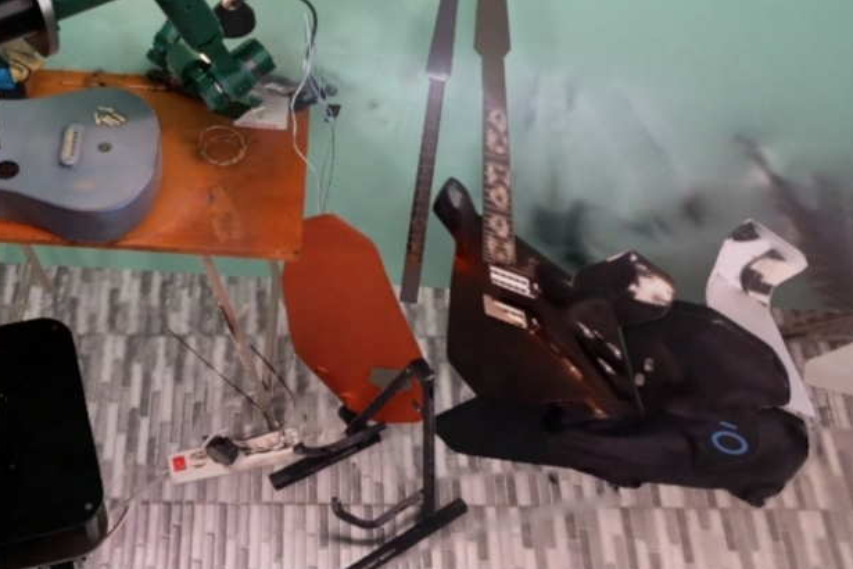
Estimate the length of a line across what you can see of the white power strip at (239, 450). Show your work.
Actual span ≈ 27.9 cm
Edges: (167, 465), (298, 438)
Apparent span = √((298 - 167)² + (465 - 438)²) = 134 px
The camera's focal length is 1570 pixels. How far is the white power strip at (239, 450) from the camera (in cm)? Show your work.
Depth = focal length × actual span / apparent span = 1570 × 27.9 / 134 = 326.9 cm
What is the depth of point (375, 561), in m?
3.127
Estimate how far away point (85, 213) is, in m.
2.836
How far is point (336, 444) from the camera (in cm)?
324.9
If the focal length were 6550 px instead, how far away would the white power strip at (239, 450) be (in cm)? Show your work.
Depth = focal length × actual span / apparent span = 6550 × 27.9 / 134 = 1363.8 cm
